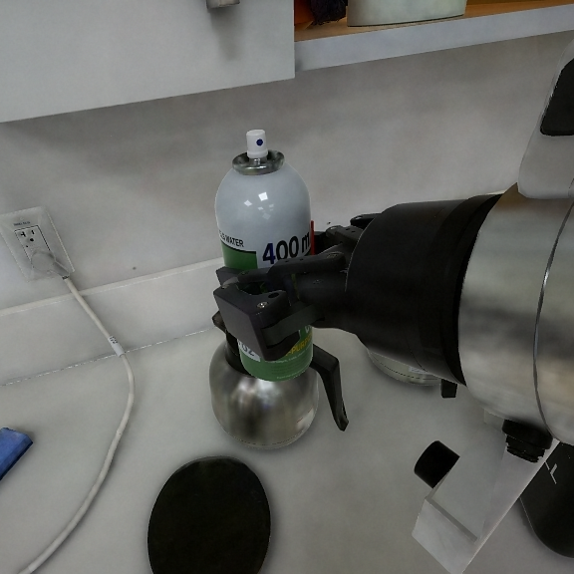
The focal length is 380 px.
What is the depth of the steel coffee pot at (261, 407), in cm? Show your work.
Real size ≈ 18.0 cm
Edges: (210, 393), (341, 393)
Size in the image = 341 - 210 = 131 px
Distance from the camera = focal length × real size / size in the image = 380 × 18.0 / 131 = 52.2 cm
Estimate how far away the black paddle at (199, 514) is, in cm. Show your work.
Real size ≈ 15.1 cm
Edges: (150, 514), (269, 514)
Size in the image = 269 - 150 = 119 px
Distance from the camera = focal length × real size / size in the image = 380 × 15.1 / 119 = 48.2 cm
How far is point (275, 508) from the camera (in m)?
0.485
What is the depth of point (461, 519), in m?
0.139
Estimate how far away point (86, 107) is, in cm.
24.2
